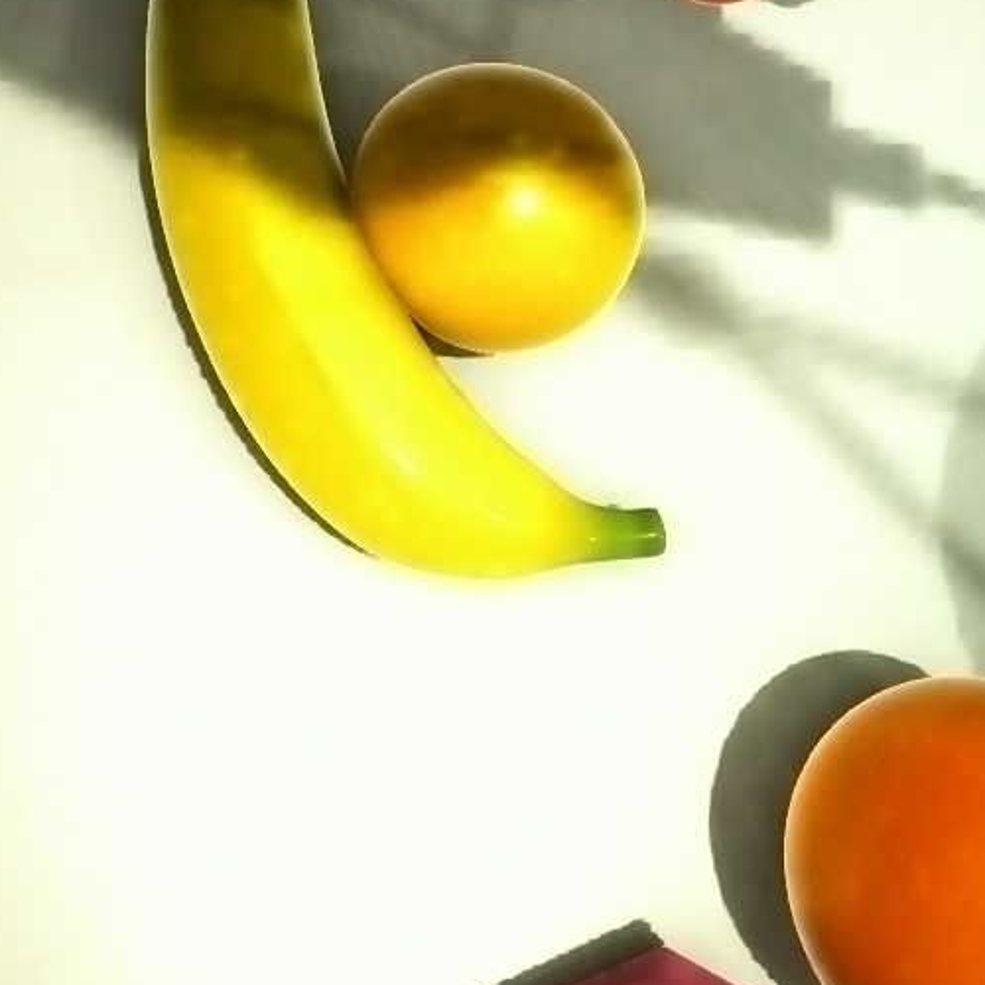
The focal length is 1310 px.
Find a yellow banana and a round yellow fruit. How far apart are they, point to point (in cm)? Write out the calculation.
Yellow banana: pixel (394, 475), depth ≈ 25.1 cm
Round yellow fruit: pixel (450, 209), depth ≈ 24.8 cm
Difference across the image ≈ 5.2 cm
Depth difference = 25.1 - 24.8 = 0.3 cm
Distance = sqrt(difference across the image^2 + depth difference^2) = sqrt(5.2^2 + 0.3^2) = 5.2 cm
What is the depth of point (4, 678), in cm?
25.8
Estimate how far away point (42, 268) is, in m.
0.282
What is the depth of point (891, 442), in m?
0.312
